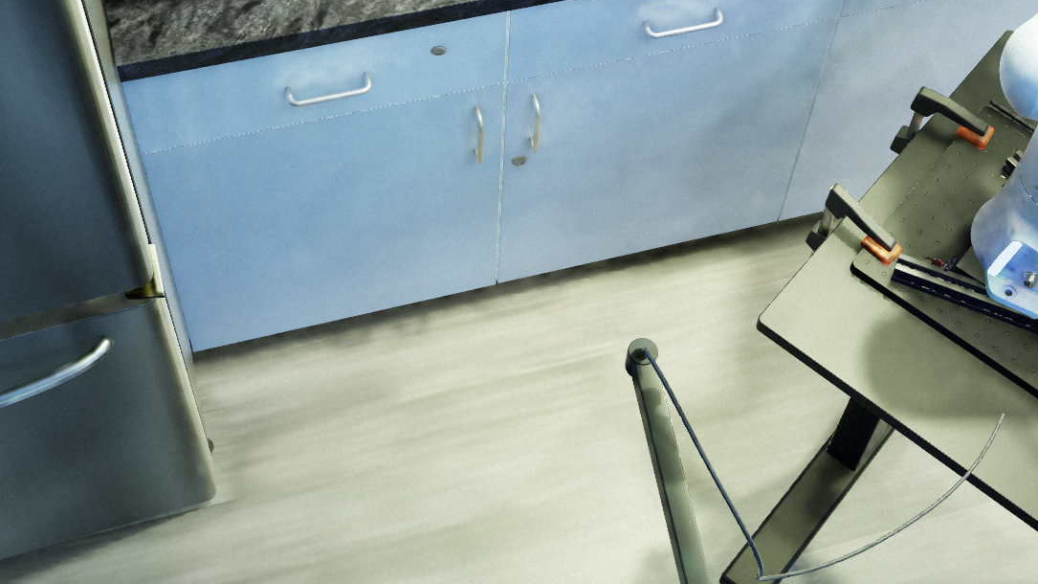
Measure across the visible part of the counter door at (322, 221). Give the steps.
Physical size: about 48.1 cm
Opposite edges: (166, 252), (500, 188)
Apparent size = sqrt((500 - 166)^2 + (252 - 188)^2) = 340 px
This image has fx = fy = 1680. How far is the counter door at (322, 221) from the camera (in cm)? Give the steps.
Depth = focal length * physical size / apparent size = 1680 * 48.1 / 340 = 237.7 cm
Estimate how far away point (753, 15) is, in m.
2.302
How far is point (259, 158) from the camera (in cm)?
222.9
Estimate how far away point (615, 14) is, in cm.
220.6
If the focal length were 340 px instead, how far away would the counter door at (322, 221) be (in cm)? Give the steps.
Depth = focal length * physical size / apparent size = 340 * 48.1 / 340 = 48.1 cm
